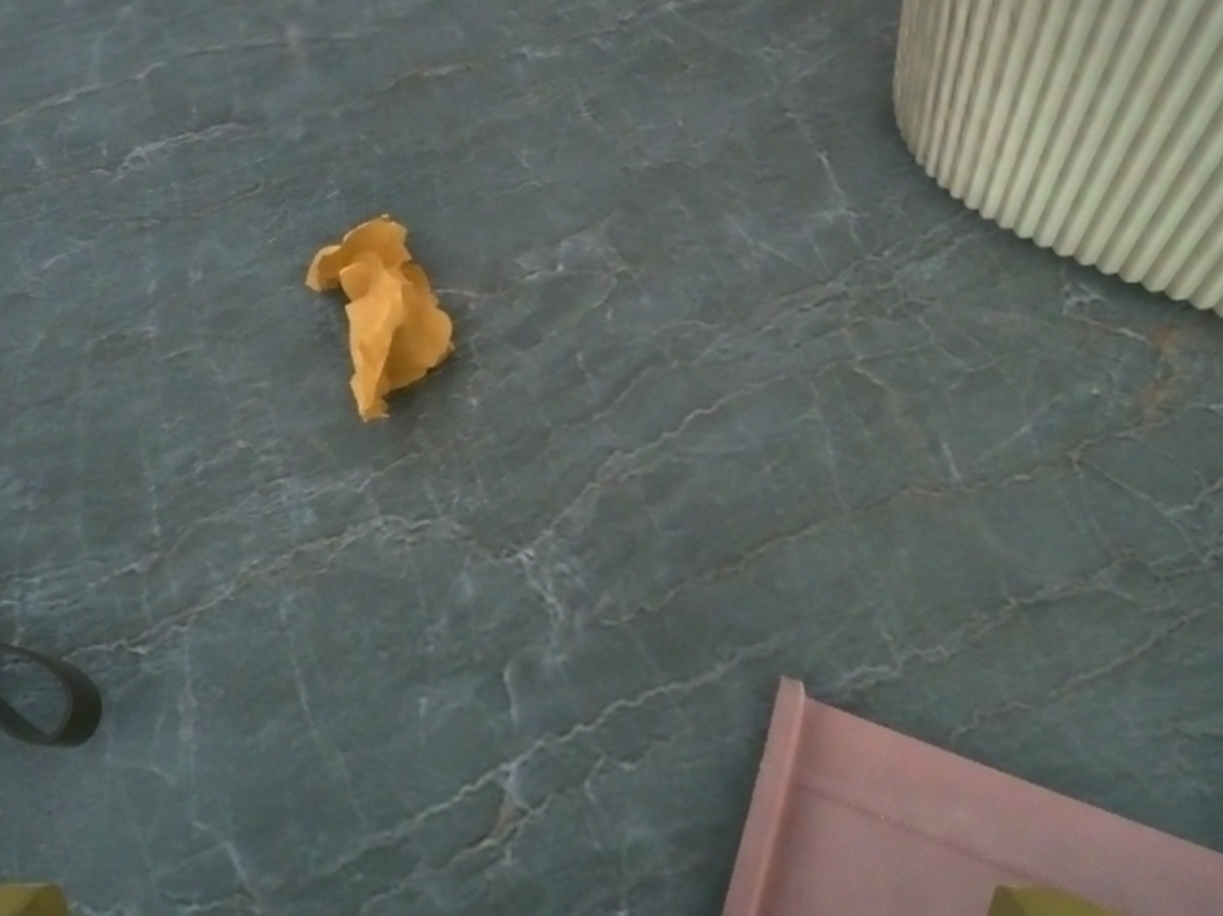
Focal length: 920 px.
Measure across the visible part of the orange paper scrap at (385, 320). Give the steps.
Physical size ≈ 4.1 cm
Edges: (349, 232), (411, 382)
Size in the image = √((411 − 349)² + (382 − 232)²) = 162 px
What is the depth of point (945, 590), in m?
0.186
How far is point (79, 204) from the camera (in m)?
0.270
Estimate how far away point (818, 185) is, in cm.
24.3
